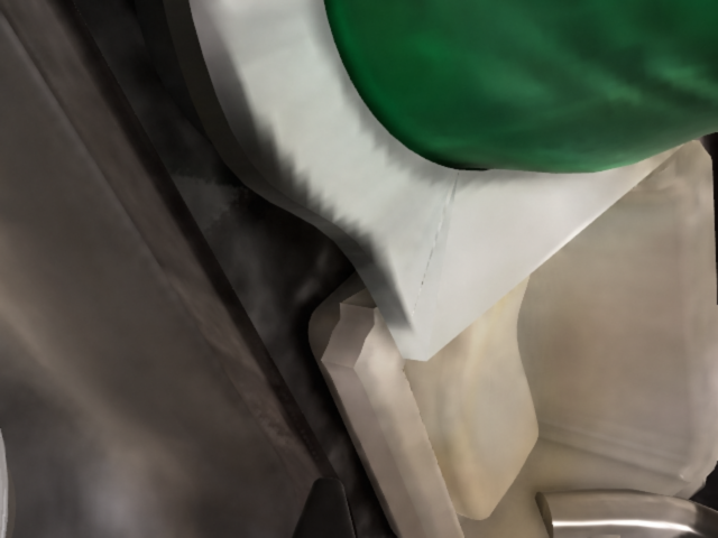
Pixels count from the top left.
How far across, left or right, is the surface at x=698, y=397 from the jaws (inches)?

right 4.3 inches

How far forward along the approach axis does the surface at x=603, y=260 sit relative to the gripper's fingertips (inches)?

3.1 inches

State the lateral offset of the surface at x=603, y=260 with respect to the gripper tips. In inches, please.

right 3.0 inches

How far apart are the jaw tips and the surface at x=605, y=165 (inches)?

3.0 inches

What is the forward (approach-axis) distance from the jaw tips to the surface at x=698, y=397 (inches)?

2.4 inches

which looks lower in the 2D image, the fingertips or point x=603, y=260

the fingertips

